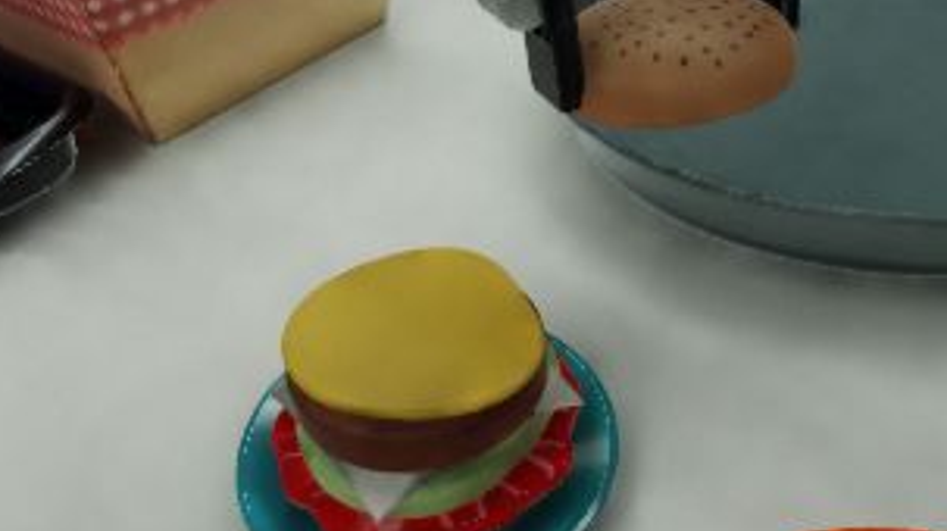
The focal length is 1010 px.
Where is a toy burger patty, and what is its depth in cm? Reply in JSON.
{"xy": [382, 441], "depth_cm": 22.3}
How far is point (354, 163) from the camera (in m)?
0.409
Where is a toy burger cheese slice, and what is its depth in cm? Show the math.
Location: (445, 326)
Endpoints: (284, 332), (543, 332)
Size in pixels = 543 − 284 = 259 px
Actual size ≈ 6.6 cm
Depth = focal length × actual size / size in pixels = 1010 × 6.6 / 259 = 25.7 cm
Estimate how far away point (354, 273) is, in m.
0.273
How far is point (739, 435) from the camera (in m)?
0.262
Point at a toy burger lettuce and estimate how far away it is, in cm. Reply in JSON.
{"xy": [426, 498], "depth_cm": 22.6}
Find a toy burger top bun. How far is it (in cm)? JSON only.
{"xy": [695, 45], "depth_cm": 25.4}
